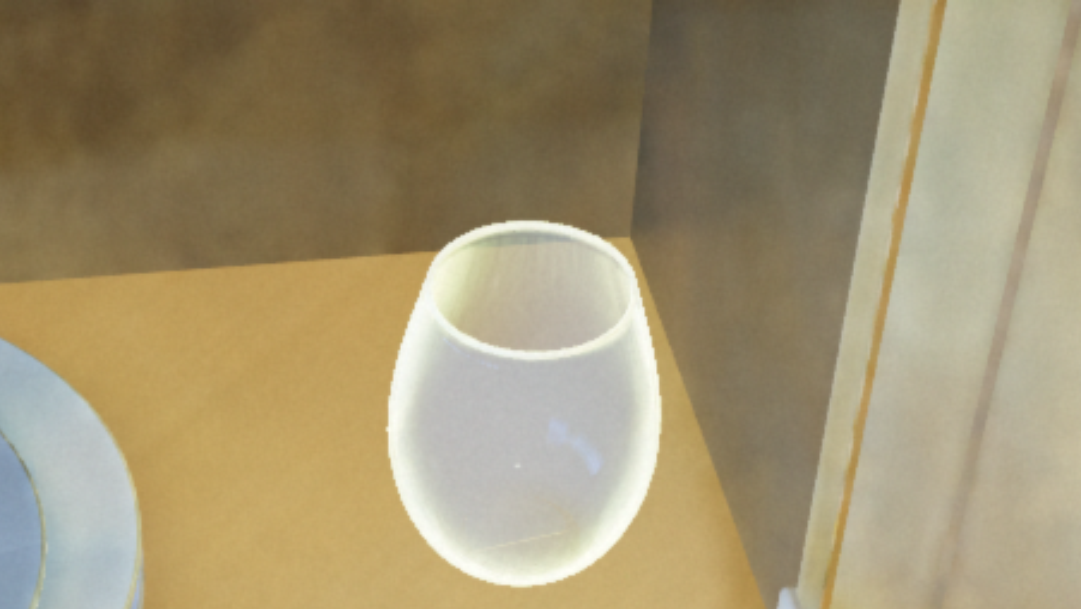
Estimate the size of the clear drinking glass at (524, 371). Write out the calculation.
Physical span: about 11.7 cm
Edge pixels: (524, 220), (524, 584)
Apparent span = 584 - 220 = 364 px
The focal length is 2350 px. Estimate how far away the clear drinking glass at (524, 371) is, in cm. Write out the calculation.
Depth = focal length * physical span / apparent span = 2350 * 11.7 / 364 = 75.5 cm
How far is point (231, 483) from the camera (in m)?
0.813
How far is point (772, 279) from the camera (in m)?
0.740
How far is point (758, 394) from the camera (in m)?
0.768
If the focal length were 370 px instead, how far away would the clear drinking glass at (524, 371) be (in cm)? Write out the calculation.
Depth = focal length * physical span / apparent span = 370 * 11.7 / 364 = 11.9 cm
